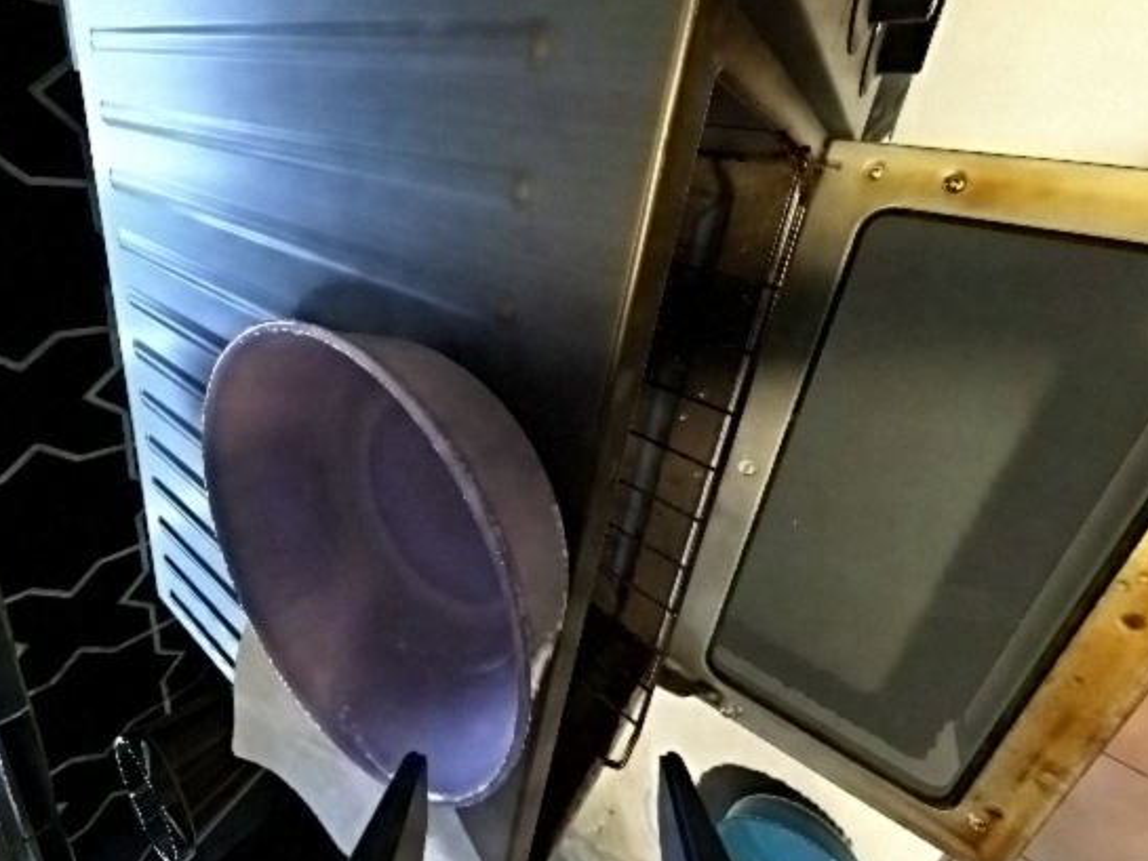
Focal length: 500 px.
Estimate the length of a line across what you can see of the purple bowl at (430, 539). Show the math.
Actual size ≈ 10.0 cm
Edge pixels: (283, 320), (510, 772)
Apparent size = sqrt((510 - 283)^2 + (772 - 320)^2) = 506 px
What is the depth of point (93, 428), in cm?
40.5
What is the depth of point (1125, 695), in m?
0.22
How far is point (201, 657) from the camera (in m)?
0.56
